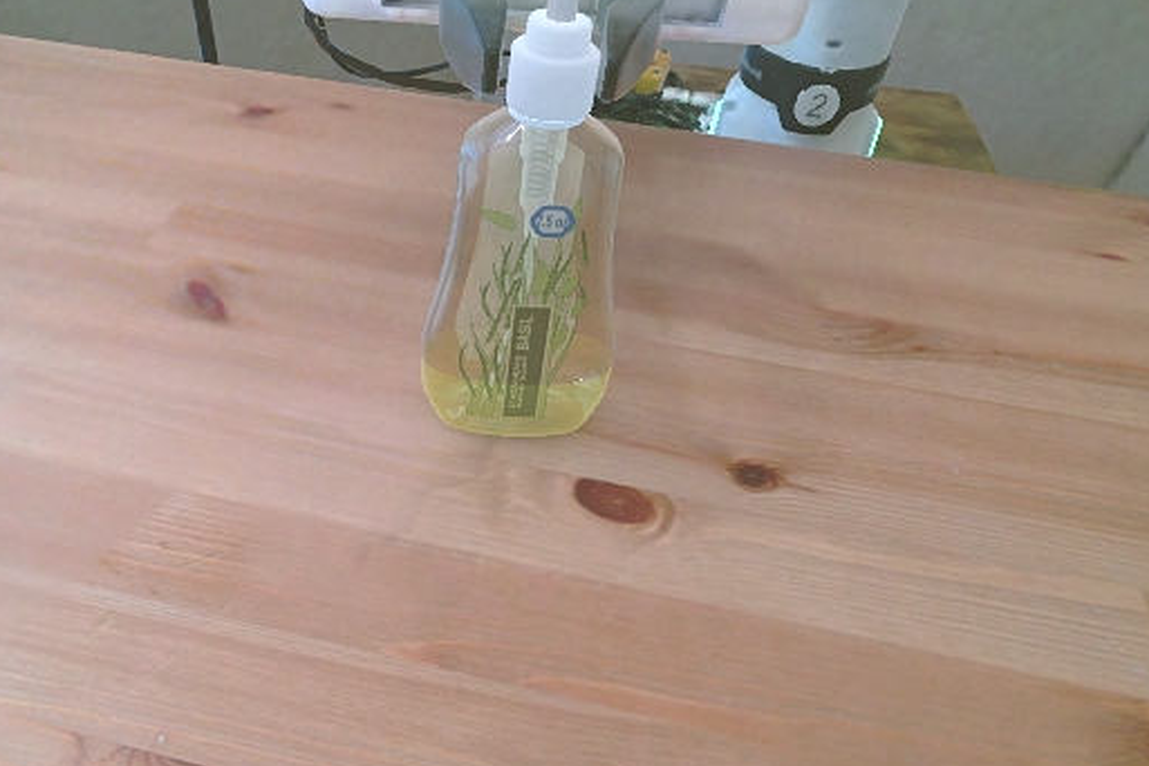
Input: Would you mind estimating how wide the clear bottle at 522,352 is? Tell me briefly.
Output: The clear bottle at 522,352 is approximately 6.0 cm in width.
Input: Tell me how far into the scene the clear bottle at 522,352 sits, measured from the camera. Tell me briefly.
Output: The camera is separated from the clear bottle at 522,352 by 30.9 cm.
